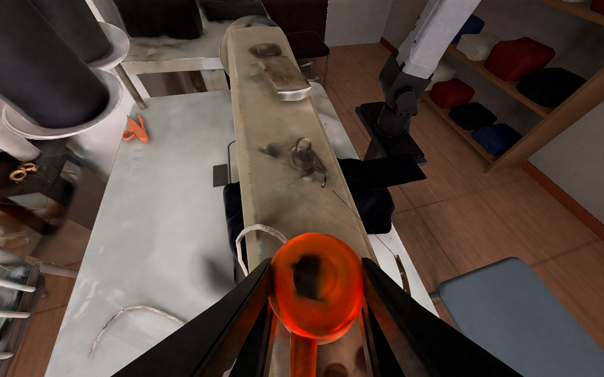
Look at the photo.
How far must you still advance to be level with the black fabric panel seen at (x=385, y=166)? No need to be exact.
Answer: Roughly 28 centimeters.
So is the black fabric panel seen at (x=385, y=166) left of the fingers, or right of them?
Answer: Right, as far as I can tell.
What is the remaining forward travel for the fingers to reach the metal plate seen at (x=273, y=73)? No need to be exact.
Answer: About 17 centimeters.
Horizontally speaking, is the metal plate seen at (x=273, y=73) right of the tool tip?
Answer: no
